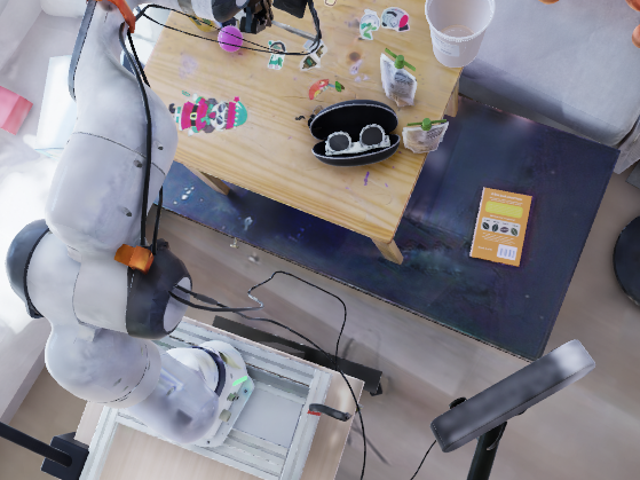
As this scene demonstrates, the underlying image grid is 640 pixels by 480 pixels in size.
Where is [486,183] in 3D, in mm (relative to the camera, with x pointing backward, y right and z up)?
(-1631, 450, 152)

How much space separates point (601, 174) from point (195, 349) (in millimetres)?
1137

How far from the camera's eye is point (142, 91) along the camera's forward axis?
0.648m

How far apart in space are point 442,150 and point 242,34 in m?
0.696

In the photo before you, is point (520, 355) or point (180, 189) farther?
point (180, 189)

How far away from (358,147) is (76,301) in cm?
60.2

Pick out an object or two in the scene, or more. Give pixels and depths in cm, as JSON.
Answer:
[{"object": "orange book", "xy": [510, 230], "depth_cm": 158.9}, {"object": "white spotted sunglasses", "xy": [368, 141], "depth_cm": 111.4}, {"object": "plastic cup", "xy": [476, 10], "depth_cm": 108.9}, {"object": "drink pouch", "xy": [402, 93], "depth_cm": 111.4}]

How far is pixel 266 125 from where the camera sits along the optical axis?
3.897 feet

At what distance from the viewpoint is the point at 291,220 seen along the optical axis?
67.08 inches

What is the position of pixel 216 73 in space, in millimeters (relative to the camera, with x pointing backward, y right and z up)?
(-1226, -207, 334)

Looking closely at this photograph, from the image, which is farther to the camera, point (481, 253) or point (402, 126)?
point (481, 253)

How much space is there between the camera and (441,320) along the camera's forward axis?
1.586 metres

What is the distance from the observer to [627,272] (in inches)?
73.76

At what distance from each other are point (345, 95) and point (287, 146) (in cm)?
14.8

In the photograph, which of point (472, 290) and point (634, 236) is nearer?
point (472, 290)

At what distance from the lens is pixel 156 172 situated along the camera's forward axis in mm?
668

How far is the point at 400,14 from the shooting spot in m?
1.183

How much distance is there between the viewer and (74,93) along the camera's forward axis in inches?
27.28
